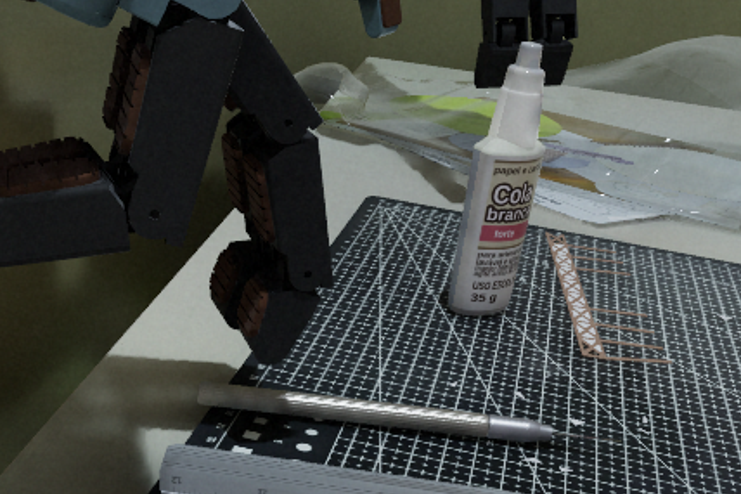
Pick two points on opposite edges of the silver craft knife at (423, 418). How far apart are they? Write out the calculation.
Actual span ≈ 14.1 cm
Edge pixels: (199, 392), (609, 440)
Span in the image = √((609 - 199)² + (440 - 392)²) = 413 px
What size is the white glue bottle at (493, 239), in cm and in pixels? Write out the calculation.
Actual span ≈ 7.5 cm
Edge pixels: (480, 315), (510, 142)
Span in the image = √((510 - 480)² + (315 - 142)²) = 176 px
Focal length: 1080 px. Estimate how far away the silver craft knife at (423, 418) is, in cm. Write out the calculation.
Depth = focal length × actual span / span in the image = 1080 × 14.1 / 413 = 36.9 cm
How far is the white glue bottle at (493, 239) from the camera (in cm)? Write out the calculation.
Depth = focal length × actual span / span in the image = 1080 × 7.5 / 176 = 46.0 cm
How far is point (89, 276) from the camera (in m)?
1.256
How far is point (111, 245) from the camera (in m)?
0.251
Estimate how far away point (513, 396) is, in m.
0.407
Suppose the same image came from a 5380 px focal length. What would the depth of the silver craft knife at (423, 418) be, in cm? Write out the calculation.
Depth = focal length × actual span / span in the image = 5380 × 14.1 / 413 = 183.7 cm
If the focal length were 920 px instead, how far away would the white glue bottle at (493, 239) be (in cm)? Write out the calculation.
Depth = focal length × actual span / span in the image = 920 × 7.5 / 176 = 39.2 cm
